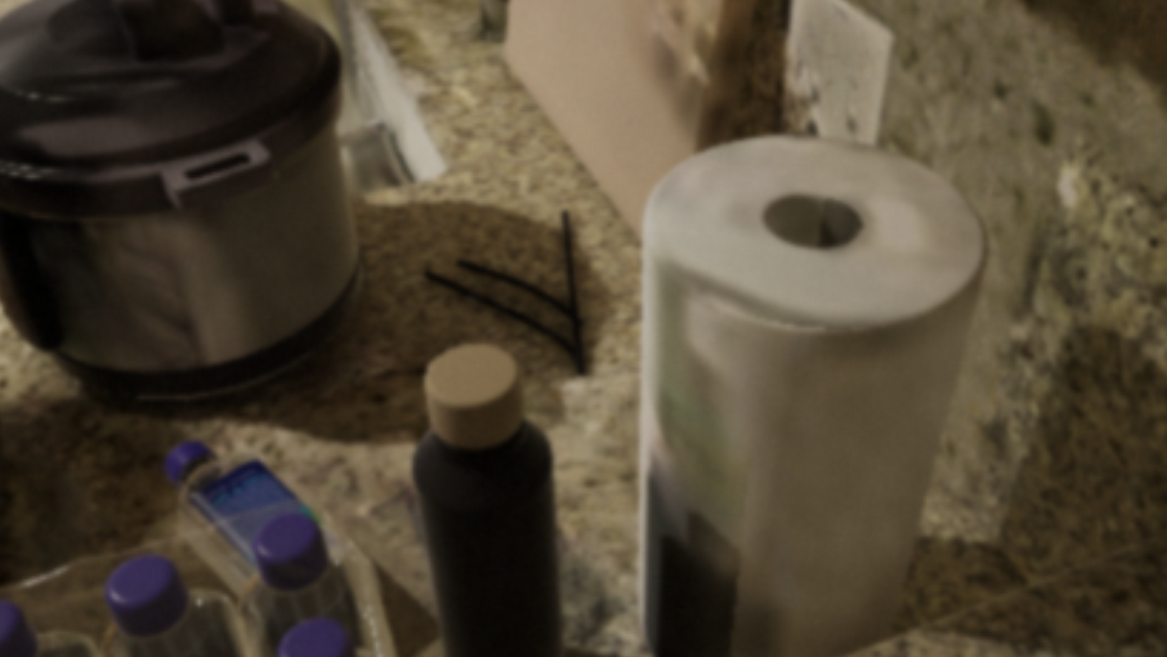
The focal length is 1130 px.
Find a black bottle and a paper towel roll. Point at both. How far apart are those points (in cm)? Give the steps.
Black bottle: pixel (511, 543), depth ≈ 51.9 cm
Paper towel roll: pixel (855, 253), depth ≈ 47.8 cm
Offset across the image ≈ 19.9 cm
Depth offset = 51.9 − 47.8 = 4.1 cm
Distance = √(offset across the image² + depth offset²) = √(19.9² + 4.1²) = 20.3 cm
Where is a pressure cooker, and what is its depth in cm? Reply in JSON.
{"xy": [184, 317], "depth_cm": 77.0}
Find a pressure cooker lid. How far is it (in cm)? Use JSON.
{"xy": [205, 81], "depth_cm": 70.8}
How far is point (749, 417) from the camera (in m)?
0.48
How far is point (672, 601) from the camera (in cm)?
59.9
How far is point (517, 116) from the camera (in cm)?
114.7
